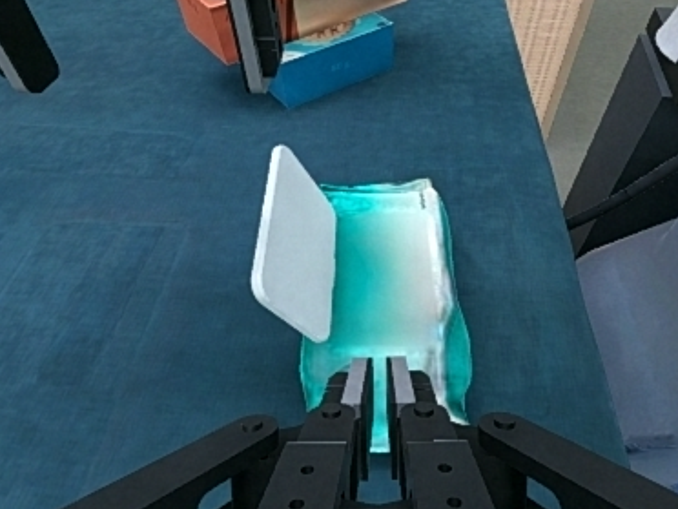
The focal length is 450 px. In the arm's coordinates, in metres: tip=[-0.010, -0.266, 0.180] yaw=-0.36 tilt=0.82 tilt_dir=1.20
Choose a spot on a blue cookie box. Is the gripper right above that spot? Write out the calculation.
Blue cookie box: at (297, 83)
Where the gripper would land: (380, 480)
Offset right in the image ≈ -0.079 m
Offset up in the image ≈ 0.359 m
Image right, in the arm's axes = (cos(yaw), sin(yaw)) = (cos(-0.36), sin(-0.36)) = (0.936, -0.352)
Image up, in the arm's axes = (-sin(yaw), cos(yaw)) = (0.352, 0.936)
Move = offset right × image right + offset up × image up = -0.079 × (0.936, -0.352) + 0.359 × (0.352, 0.936) = (0.052, 0.364) m
Goal = tip + move = (-0.010, -0.266) + (0.052, 0.364) = (0.042, 0.098) m
Length of the move = √(0.052² + 0.364²) = 0.368 m
Lined up (within 0.02 m)? 0.368 ≥ 0.02, so no
